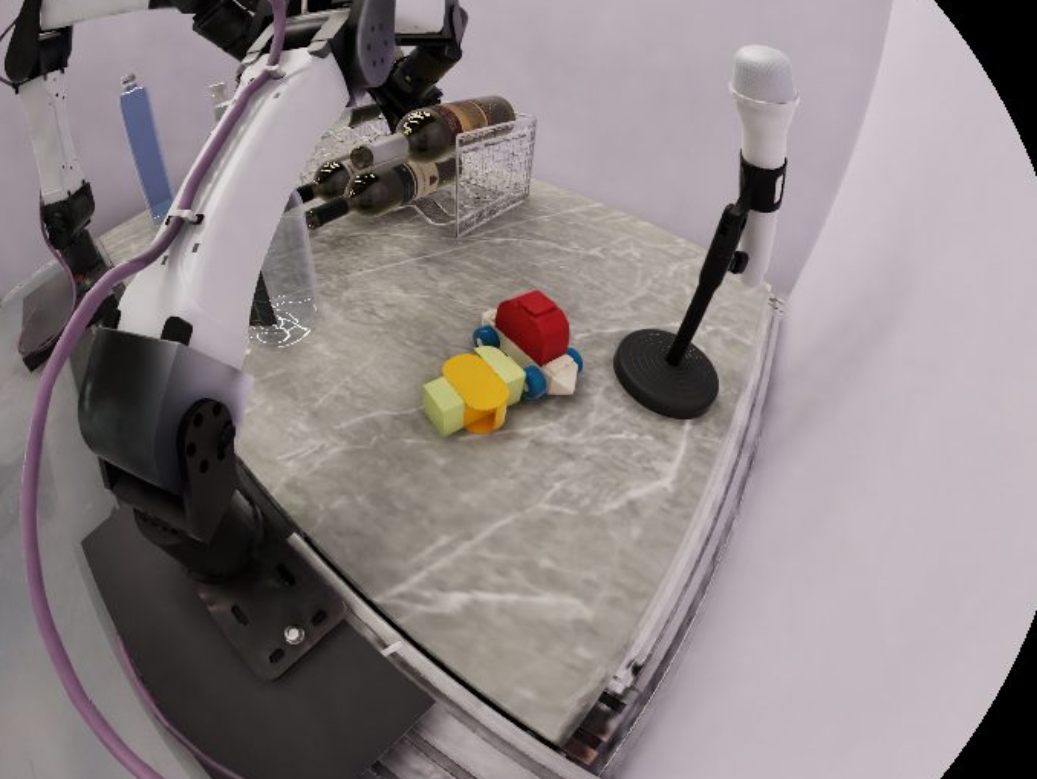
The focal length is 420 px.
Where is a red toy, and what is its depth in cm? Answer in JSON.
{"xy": [537, 326], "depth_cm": 33.6}
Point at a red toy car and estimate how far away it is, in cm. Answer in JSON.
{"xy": [555, 372], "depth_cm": 35.1}
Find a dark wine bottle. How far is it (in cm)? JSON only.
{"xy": [425, 140], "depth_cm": 44.1}
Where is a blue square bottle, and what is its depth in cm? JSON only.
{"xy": [150, 158], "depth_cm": 54.6}
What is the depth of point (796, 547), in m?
0.199
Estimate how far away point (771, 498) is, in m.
0.283
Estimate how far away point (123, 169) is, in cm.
63.4
